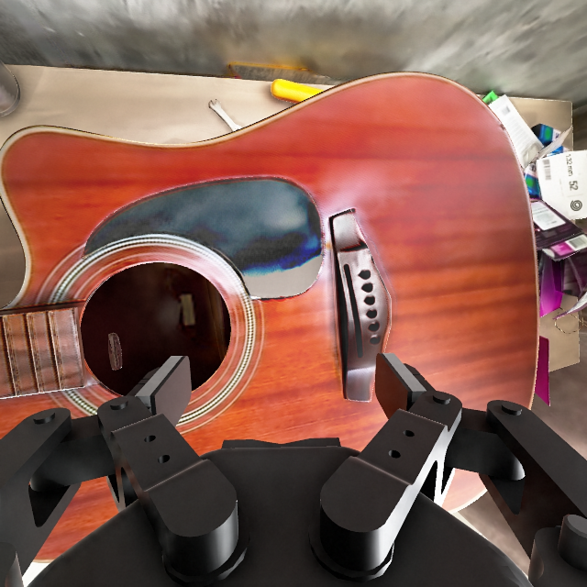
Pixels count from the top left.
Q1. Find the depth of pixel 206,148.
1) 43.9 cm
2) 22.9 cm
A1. 2

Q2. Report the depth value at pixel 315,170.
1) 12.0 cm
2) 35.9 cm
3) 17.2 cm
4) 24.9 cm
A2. 4

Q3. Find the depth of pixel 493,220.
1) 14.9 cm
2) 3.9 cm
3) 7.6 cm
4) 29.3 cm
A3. 4

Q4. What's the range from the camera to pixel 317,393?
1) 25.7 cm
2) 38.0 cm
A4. 1

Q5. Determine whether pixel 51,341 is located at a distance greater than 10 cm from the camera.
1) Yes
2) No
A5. 1

